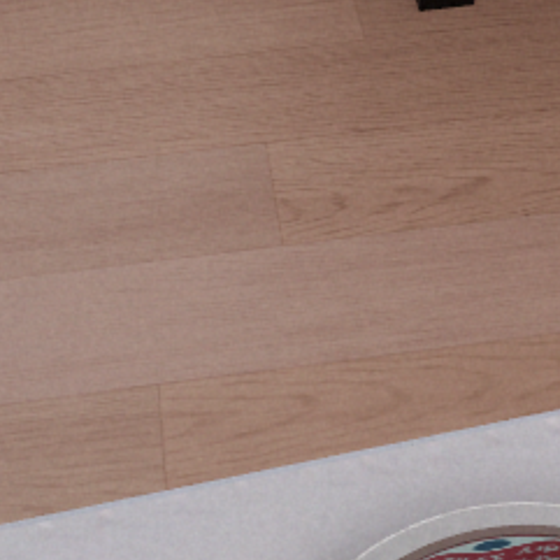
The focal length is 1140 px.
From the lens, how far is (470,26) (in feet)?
4.456

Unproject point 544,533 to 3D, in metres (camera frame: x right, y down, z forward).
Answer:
(0.043, 0.041, 0.185)

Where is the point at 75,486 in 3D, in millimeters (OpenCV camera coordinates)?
(-182, 184, 1022)

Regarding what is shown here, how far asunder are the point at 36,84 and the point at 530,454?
46.61 inches

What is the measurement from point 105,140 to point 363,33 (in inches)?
13.37

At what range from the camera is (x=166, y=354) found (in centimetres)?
110.0

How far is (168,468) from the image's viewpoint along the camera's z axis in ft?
3.380

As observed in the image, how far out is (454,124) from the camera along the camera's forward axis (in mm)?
1265

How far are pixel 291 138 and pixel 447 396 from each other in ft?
1.180

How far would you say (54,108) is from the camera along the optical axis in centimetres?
129.8

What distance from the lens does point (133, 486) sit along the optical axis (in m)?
1.021

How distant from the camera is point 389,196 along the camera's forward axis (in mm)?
1207

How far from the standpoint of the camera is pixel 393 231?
1.180 metres

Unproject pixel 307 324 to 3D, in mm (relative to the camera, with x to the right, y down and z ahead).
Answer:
(27, 43, 1116)

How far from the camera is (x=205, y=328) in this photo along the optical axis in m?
1.116
